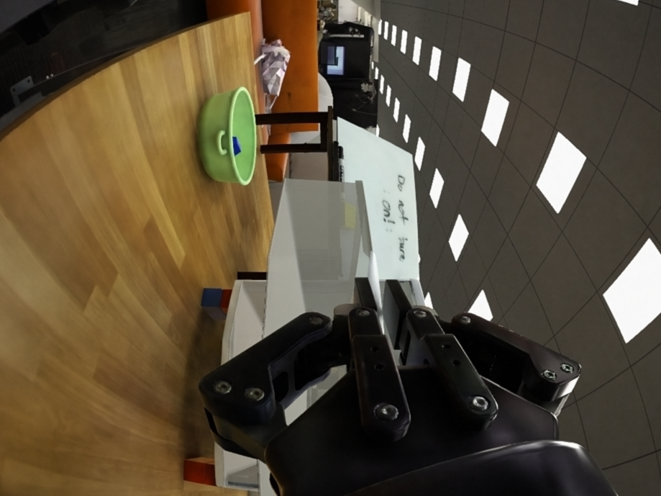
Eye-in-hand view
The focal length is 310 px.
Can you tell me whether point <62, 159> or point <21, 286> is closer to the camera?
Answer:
Should be point <21, 286>.
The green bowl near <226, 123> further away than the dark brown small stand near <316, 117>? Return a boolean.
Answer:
False
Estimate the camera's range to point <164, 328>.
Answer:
Close to 0.300m.
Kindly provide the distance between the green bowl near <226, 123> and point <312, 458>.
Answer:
The distance is about 0.401m.
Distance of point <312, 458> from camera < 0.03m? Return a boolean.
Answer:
False
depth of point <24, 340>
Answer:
Point <24, 340> sits about 0.112m away.
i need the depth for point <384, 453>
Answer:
Estimated at 0.062m.
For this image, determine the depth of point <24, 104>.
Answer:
0.453m or so.
